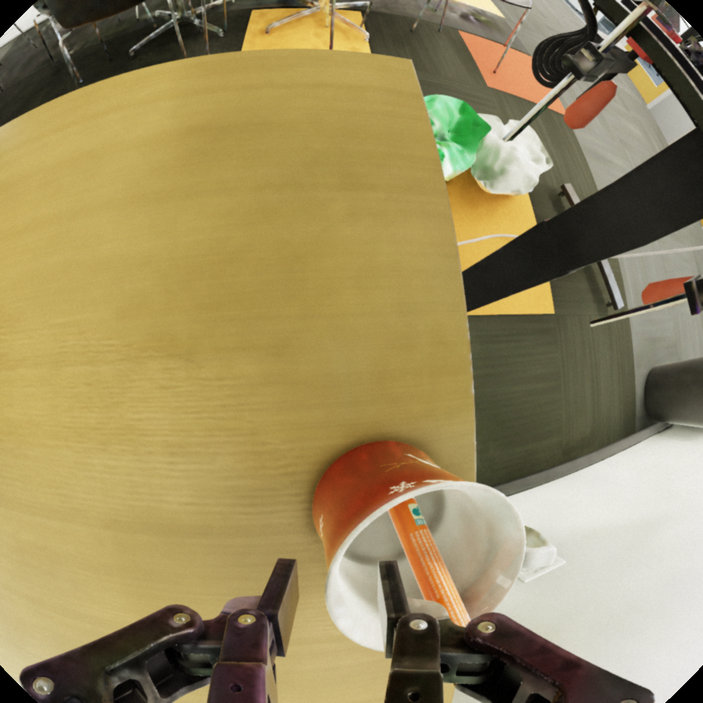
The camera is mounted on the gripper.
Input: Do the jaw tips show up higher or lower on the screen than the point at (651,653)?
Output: higher
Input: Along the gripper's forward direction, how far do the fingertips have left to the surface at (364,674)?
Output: 9.3 cm
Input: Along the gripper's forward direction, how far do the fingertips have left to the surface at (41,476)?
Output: 4.7 cm
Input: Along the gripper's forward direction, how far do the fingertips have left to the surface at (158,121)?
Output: 5.6 cm
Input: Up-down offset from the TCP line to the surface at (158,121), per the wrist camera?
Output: up by 29.4 cm
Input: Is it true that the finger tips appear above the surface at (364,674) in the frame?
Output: yes
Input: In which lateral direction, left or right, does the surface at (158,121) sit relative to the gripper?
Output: left
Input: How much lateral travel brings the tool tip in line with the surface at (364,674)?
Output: right by 1.7 cm
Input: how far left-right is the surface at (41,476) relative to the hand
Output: left by 23.6 cm
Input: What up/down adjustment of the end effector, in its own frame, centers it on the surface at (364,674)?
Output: down by 18.5 cm
